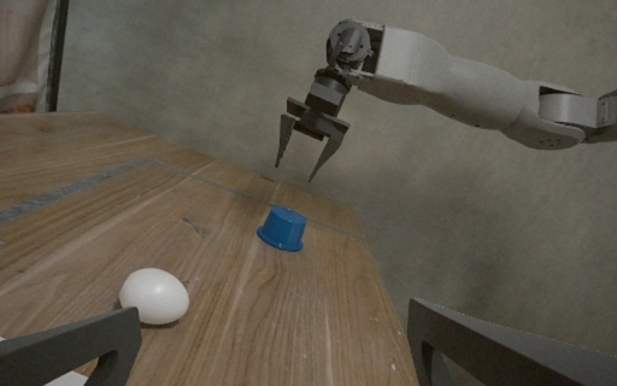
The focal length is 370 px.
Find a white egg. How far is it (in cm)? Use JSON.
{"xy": [142, 287], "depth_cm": 30.1}
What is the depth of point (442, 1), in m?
0.89
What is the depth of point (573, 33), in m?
0.90
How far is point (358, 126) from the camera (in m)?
0.95
